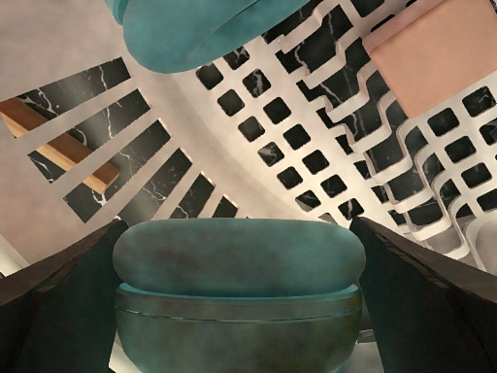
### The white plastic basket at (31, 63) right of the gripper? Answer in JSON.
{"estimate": false}

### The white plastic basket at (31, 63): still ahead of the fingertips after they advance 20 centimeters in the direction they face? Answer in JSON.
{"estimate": false}

